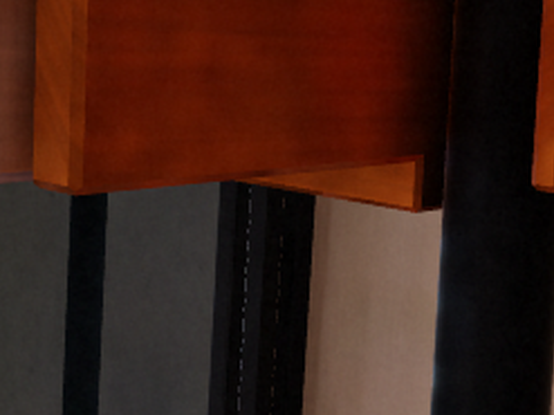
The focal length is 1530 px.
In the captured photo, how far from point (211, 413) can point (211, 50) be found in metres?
0.32

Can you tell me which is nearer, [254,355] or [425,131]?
[425,131]

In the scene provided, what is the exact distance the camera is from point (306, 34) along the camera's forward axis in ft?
0.44

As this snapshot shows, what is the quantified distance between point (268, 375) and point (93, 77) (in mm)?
317

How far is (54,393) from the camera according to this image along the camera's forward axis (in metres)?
1.94

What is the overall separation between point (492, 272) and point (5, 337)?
75.09 inches

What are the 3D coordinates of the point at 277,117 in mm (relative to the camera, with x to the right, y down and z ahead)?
(0, -8, 134)

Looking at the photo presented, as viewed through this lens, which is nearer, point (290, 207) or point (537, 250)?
point (537, 250)

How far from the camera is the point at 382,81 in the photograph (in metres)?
0.14

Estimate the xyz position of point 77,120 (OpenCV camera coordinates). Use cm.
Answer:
(-1.5, -0.7, 11.8)

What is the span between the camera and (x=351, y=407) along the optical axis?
1.408 ft

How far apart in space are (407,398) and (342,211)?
0.178 ft

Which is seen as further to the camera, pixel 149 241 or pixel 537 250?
pixel 149 241

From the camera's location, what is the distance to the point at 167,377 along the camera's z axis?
1783mm

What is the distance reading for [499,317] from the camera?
14.6 centimetres

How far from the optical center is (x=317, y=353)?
1.434 ft

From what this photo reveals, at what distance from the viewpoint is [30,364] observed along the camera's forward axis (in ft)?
6.48
